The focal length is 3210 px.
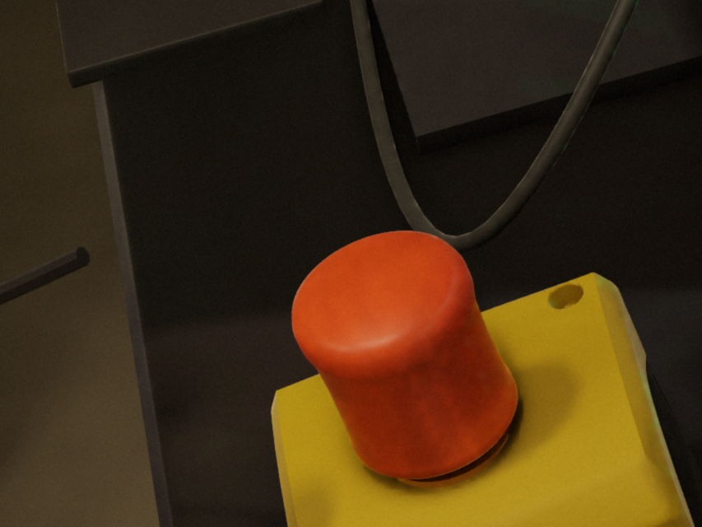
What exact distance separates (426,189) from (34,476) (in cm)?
121.2

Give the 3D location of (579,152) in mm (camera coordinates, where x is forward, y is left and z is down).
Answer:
(826, -59, -29)

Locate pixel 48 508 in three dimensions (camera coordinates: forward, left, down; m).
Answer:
(1.986, 0.187, 0.152)

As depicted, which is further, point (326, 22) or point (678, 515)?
point (326, 22)

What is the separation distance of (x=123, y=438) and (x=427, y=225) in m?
1.25

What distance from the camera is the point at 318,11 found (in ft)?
2.95

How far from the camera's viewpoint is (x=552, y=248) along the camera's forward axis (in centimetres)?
79.9

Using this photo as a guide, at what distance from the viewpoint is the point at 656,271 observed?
784mm

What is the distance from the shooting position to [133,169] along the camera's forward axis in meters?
0.86

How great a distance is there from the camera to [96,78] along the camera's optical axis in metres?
0.90

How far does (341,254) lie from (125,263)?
20.4cm

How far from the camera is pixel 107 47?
904mm

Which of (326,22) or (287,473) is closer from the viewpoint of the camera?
(287,473)

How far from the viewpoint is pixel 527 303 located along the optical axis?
691 millimetres

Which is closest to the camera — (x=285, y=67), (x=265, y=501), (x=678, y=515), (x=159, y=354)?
(x=678, y=515)

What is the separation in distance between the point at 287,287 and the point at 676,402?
0.377ft

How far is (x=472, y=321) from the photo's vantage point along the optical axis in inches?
25.36
